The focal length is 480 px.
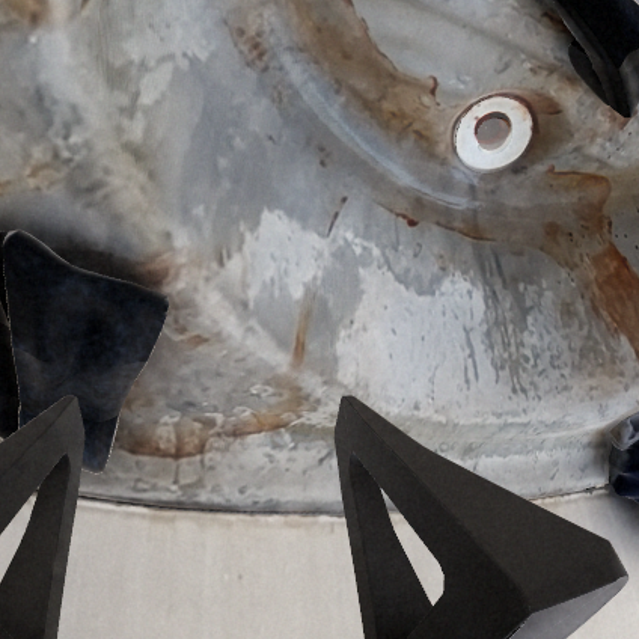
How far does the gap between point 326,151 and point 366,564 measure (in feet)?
0.80

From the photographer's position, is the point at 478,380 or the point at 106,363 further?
the point at 478,380

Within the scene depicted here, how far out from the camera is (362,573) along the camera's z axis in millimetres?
99

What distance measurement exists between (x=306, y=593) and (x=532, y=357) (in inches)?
8.71

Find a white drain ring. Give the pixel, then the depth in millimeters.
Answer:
(492, 110), 306 millimeters

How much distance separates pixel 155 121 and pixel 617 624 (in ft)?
1.45

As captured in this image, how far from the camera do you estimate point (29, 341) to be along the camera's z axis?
0.474 ft

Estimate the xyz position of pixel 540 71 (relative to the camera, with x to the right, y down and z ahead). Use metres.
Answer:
(0.143, -0.146, 0.249)

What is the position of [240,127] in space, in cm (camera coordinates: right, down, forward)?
(-3.7, -9.5, 22.1)

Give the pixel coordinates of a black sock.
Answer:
(86, 327)

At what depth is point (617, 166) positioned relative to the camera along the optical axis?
0.32 meters

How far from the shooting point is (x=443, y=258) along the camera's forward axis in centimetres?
34.3

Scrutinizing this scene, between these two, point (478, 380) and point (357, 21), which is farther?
point (478, 380)

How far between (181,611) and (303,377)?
136 millimetres

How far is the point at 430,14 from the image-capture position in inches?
8.62

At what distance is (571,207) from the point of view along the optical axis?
36.1 cm

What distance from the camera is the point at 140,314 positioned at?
0.15 metres

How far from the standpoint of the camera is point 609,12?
0.576 feet

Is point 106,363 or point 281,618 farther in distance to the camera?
point 281,618
